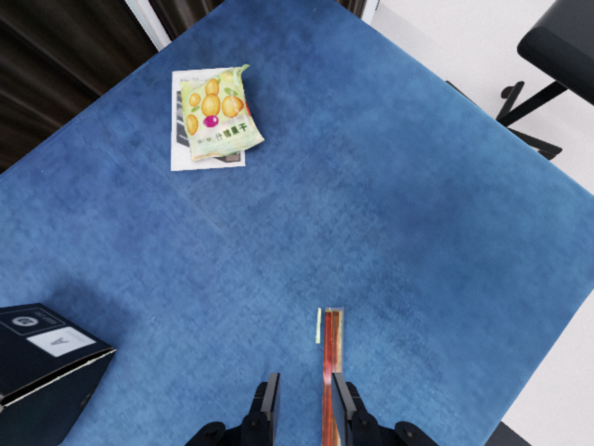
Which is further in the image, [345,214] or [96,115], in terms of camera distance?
[96,115]

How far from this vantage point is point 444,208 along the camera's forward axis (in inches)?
9.45

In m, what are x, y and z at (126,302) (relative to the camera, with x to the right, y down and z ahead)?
(-0.187, 0.087, 0.222)

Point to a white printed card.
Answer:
(176, 163)

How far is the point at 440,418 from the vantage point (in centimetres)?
20.5

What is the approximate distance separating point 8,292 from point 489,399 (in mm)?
527

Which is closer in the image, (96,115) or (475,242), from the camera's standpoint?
(475,242)

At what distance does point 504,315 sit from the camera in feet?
0.724

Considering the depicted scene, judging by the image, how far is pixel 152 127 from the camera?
25.7 centimetres

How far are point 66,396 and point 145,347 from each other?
59mm

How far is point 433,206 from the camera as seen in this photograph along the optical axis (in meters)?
0.240

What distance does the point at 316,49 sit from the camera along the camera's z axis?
0.905ft

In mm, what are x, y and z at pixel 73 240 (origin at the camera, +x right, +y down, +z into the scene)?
(-257, 20, 233)

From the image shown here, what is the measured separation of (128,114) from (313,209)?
0.266 metres

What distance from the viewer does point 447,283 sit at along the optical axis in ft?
0.742

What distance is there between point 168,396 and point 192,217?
186 mm

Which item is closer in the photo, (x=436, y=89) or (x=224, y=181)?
(x=224, y=181)

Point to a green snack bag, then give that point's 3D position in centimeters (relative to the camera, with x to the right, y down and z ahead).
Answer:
(211,112), at (-9.9, -12.7, 23.3)

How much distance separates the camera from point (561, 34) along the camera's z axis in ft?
1.861
